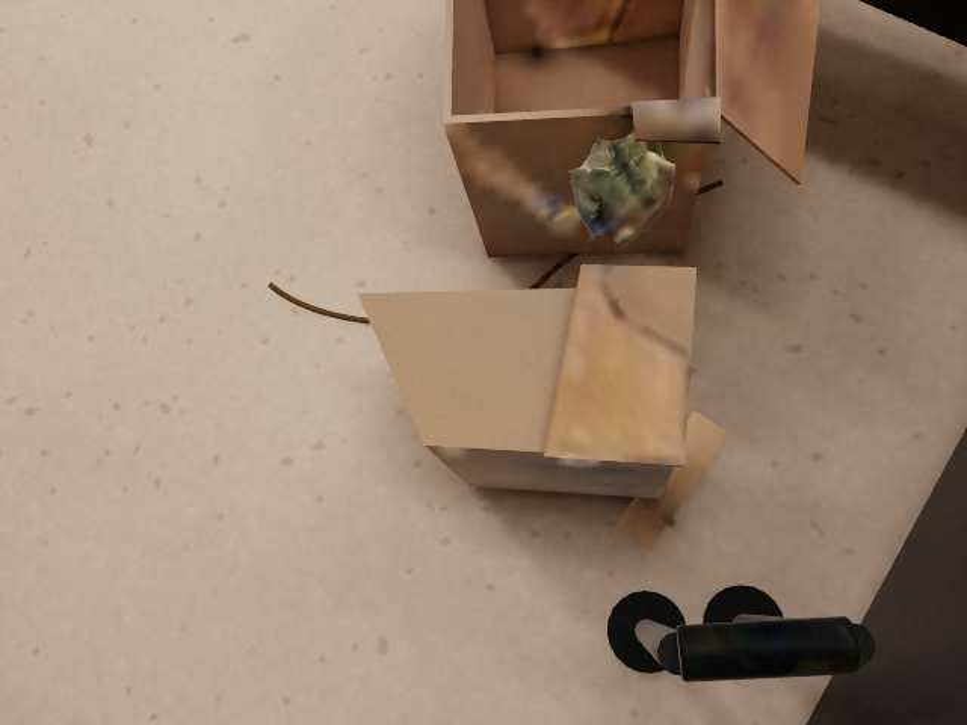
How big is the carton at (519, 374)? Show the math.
Actual size ≈ 24.4 cm
Edge pixels: (390, 368), (688, 383)
Size in the image = √((688 − 390)² + (383 − 368)²) = 298 px
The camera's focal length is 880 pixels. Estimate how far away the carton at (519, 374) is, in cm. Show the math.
Distance = focal length × actual size / size in the image = 880 × 24.4 / 298 = 72.1 cm
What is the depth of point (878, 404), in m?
0.92
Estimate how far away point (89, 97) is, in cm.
115.9
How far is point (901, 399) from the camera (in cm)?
92.1
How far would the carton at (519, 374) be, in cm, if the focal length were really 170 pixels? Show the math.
Distance = focal length × actual size / size in the image = 170 × 24.4 / 298 = 13.9 cm
